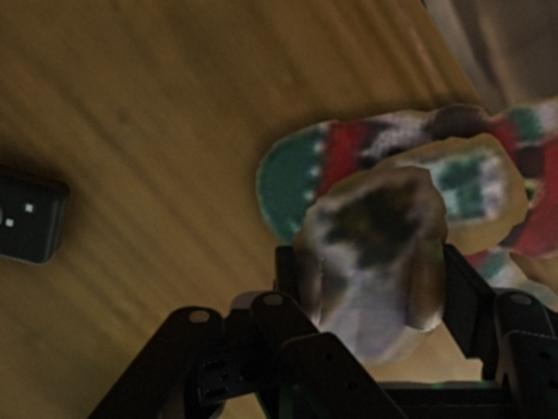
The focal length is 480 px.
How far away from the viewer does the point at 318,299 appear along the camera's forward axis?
0.16 metres

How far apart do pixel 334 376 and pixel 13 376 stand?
0.19 metres

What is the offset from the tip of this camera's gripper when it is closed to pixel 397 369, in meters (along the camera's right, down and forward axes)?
(0.028, 0.057, 0.060)

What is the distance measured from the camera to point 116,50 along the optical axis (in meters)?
0.18

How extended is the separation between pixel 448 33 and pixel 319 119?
1.04 metres

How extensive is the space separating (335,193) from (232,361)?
6.8 centimetres

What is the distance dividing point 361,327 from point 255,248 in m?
0.06

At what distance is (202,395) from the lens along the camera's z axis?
116 mm

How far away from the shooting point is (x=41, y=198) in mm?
177

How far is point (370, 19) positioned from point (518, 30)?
43.38 inches

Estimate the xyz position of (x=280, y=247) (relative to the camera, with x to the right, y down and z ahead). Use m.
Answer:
(0.001, 0.013, 0.162)

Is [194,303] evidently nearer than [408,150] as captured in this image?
No

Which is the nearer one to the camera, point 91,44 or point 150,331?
point 91,44

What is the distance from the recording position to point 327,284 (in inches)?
6.65

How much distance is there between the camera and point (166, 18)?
0.568 ft

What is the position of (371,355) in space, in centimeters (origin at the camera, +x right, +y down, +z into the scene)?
(3.5, 5.5, 18.3)

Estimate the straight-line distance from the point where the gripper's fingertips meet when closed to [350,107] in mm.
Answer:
61

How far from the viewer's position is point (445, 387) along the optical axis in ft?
0.32

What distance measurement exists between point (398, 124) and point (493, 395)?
117mm

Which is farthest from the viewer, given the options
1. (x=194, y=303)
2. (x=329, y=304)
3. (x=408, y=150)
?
(x=194, y=303)

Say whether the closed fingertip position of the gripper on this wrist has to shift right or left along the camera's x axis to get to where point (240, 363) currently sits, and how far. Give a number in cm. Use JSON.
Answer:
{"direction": "left", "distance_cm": 3.8}

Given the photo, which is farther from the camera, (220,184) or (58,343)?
(58,343)

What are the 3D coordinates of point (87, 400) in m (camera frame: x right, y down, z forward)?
(-0.091, 0.091, 0.230)

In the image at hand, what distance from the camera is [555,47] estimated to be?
1.11 meters

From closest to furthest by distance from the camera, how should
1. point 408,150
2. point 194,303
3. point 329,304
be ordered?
point 329,304
point 408,150
point 194,303

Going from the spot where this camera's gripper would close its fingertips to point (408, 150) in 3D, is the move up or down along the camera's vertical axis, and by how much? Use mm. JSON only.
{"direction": "up", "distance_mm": 43}

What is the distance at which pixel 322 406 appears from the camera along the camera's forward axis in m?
0.09
